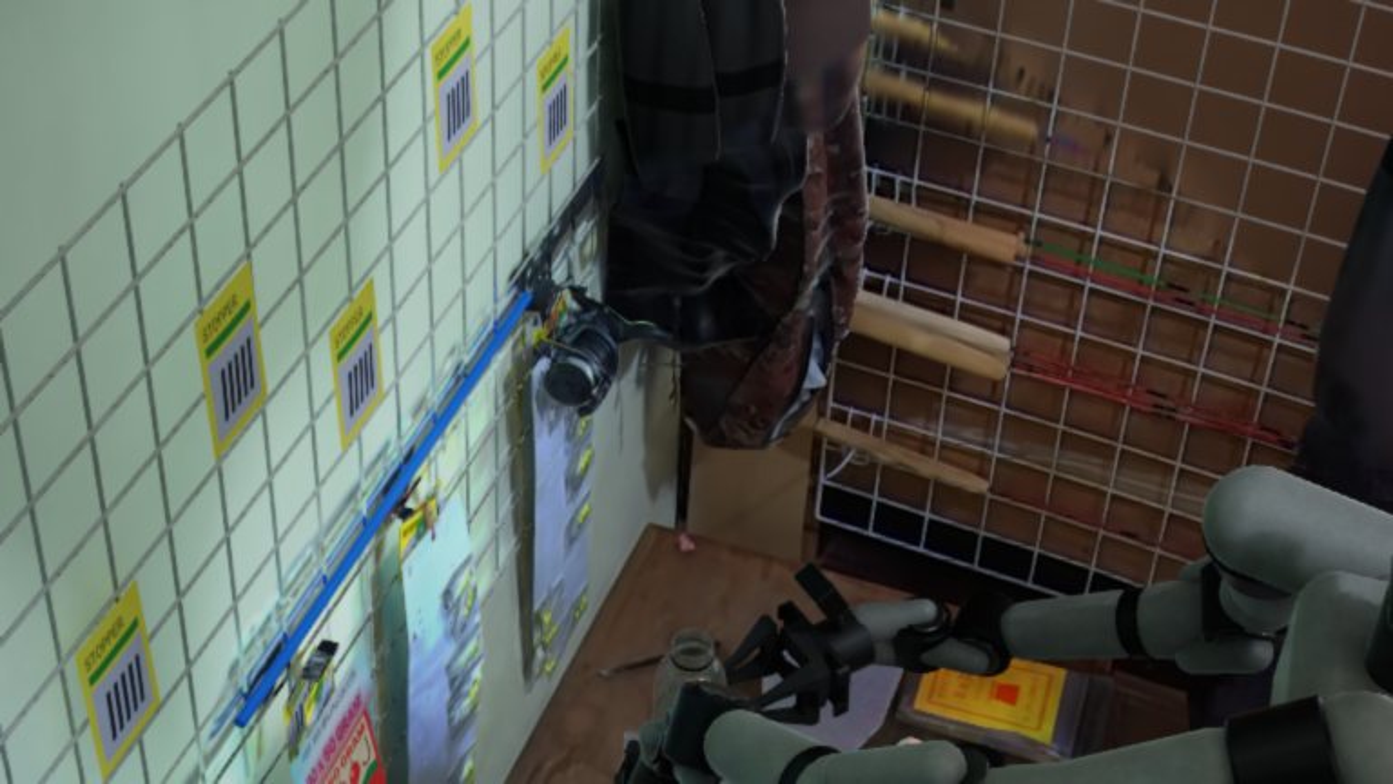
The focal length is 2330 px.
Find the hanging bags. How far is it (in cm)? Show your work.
Pixel: (726, 196)
Endpoints: (622, 182), (799, 188)
Size in the image = sqrt((799 - 622)^2 + (188 - 182)^2) = 177 px
True size ≈ 14.7 cm
Distance = focal length * true size / size in the image = 2330 * 14.7 / 177 = 193.5 cm
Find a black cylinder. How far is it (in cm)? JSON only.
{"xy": [563, 380], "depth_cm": 184.9}
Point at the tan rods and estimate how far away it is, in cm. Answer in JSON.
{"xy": [875, 320], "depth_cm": 220.9}
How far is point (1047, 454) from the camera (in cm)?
228.8
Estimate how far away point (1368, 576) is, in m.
1.680
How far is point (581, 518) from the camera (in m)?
2.081
